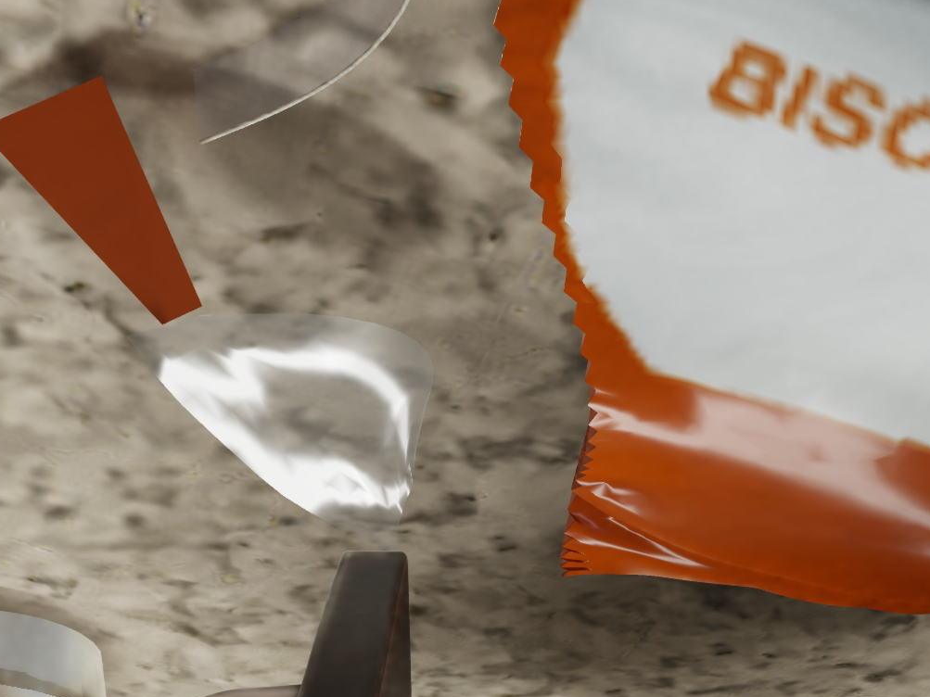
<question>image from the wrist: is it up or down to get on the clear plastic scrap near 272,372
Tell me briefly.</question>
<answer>Camera frame says up.</answer>
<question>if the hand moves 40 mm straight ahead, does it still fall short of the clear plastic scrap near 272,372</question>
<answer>no</answer>
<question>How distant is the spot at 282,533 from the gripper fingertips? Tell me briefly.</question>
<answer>The fingertips are 136 mm from the spot at 282,533.</answer>
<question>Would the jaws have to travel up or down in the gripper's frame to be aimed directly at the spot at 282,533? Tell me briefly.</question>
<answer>Move down.</answer>
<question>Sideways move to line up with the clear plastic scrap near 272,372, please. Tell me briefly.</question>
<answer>Close to 63 mm to the left.</answer>
